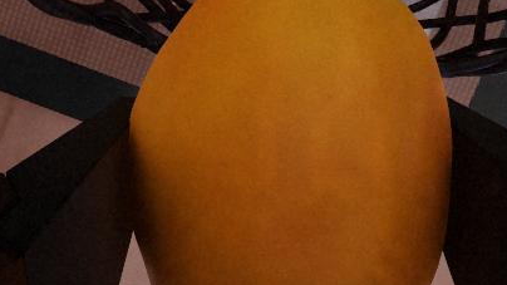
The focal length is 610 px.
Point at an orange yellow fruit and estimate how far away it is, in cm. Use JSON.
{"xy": [296, 132], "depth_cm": 7.5}
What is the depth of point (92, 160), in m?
0.079
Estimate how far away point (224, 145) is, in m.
0.075
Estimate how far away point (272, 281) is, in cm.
7.6
